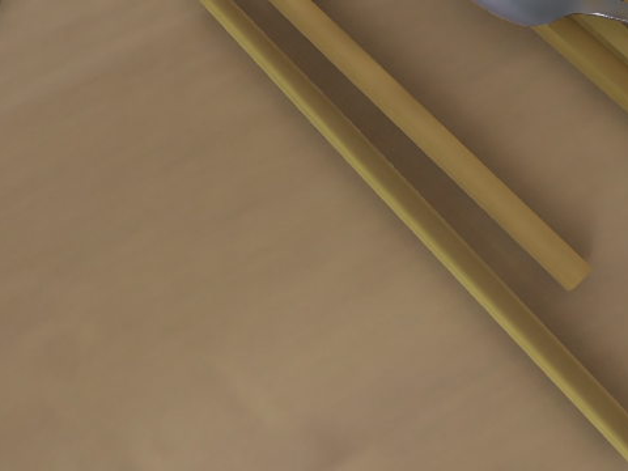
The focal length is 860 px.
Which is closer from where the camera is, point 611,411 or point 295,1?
point 611,411

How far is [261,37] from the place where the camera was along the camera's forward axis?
8.30 inches

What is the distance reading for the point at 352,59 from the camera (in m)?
0.208

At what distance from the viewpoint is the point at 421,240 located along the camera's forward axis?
0.203m

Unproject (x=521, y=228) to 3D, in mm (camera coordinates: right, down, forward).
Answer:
(48, -2, 199)

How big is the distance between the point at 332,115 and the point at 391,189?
23 millimetres

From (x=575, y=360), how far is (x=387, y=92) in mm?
76

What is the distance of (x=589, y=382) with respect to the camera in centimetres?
19.1

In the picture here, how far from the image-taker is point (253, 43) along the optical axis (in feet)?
0.691

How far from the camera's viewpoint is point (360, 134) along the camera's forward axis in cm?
20.5

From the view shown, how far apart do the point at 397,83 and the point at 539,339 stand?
69 millimetres

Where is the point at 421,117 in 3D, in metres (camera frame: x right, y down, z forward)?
(0.026, -0.028, 0.205)

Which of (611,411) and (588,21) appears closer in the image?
(611,411)

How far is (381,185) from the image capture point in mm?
202

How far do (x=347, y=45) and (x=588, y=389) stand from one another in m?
0.099

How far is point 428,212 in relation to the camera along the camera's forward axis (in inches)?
7.88
